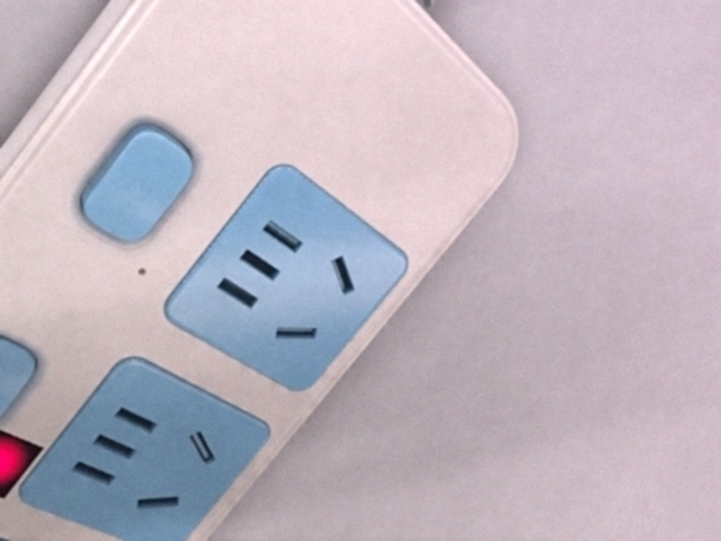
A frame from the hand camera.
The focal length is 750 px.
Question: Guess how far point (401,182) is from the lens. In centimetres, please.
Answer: Its depth is about 13.5 cm.

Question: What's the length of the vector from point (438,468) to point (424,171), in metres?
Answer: Approximately 0.104 m.

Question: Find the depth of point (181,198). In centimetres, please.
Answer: 12.2 cm from the camera.

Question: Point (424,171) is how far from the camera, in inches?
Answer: Point (424,171) sits about 5.3 in away.

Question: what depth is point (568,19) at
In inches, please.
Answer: 6.6 in.

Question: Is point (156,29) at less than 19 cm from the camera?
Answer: yes

